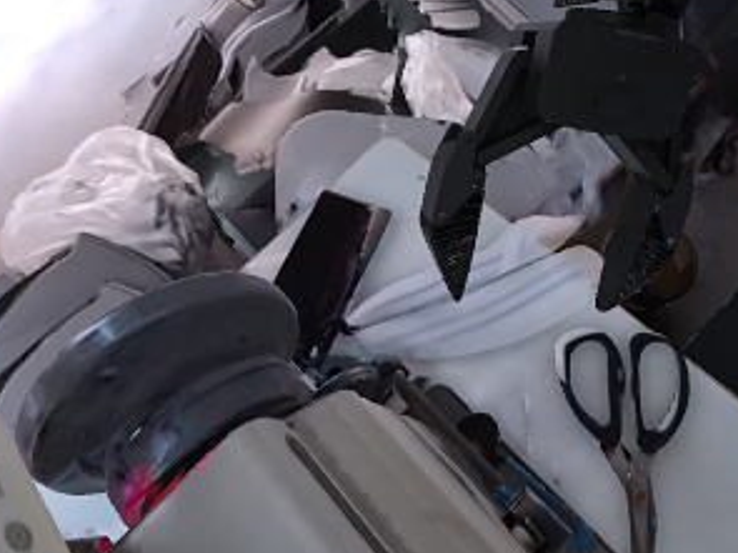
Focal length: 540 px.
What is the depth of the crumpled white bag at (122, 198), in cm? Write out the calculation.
Physical size: about 29.1 cm
Opposite edges: (20, 194), (207, 202)
Size in the image = sqrt((207 - 20)^2 + (202 - 194)^2) = 187 px
Depth = focal length * physical size / size in the image = 540 * 29.1 / 187 = 84.0 cm
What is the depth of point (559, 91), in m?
0.254
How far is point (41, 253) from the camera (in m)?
0.751
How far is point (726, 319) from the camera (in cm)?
87.6
